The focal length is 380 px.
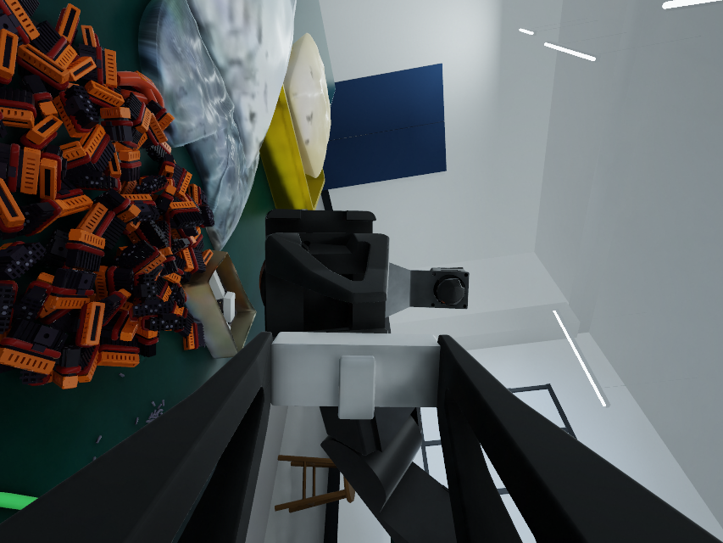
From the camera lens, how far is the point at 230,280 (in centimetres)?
63.5

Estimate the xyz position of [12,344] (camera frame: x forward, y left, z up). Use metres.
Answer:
(0.260, 0.235, -0.049)

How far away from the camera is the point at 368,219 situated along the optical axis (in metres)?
0.230

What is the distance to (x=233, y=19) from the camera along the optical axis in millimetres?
642

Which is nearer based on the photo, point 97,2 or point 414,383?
point 414,383

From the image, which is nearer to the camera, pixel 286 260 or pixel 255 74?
pixel 286 260

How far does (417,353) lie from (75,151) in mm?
368

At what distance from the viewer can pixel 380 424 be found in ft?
1.333

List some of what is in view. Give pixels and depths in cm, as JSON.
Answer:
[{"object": "white housing", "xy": [390, 361], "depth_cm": 10.6}, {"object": "curved red tube", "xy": [145, 97], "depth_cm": 46.3}]

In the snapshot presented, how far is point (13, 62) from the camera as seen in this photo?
28.3 cm

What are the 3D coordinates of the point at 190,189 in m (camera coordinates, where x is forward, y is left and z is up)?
(0.574, 0.256, 0.122)

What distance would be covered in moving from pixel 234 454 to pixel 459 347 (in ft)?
0.199

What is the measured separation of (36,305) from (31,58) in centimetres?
20.3

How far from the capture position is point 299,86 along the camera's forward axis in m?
0.881

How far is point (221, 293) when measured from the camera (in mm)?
588

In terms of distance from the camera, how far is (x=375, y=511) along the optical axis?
18.51 inches

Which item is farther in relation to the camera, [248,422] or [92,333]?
[92,333]

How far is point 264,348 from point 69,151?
344 mm
